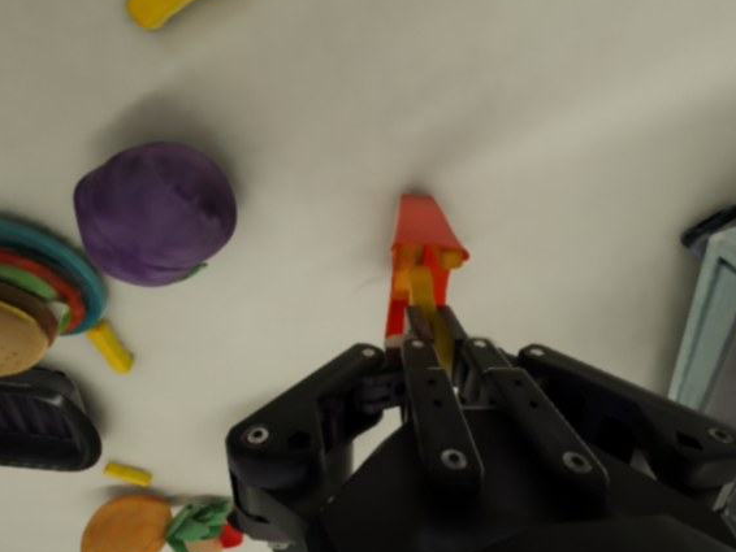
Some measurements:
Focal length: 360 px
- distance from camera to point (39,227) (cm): 23
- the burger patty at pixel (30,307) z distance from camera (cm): 22
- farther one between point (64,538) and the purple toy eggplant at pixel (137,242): point (64,538)
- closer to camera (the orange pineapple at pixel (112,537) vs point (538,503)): point (538,503)
